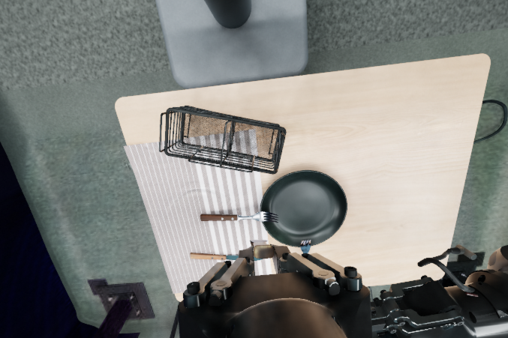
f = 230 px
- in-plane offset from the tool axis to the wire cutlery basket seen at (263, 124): right: 1 cm and up: 16 cm
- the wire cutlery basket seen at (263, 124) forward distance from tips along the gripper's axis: 17 cm
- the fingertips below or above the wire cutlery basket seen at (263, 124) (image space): below
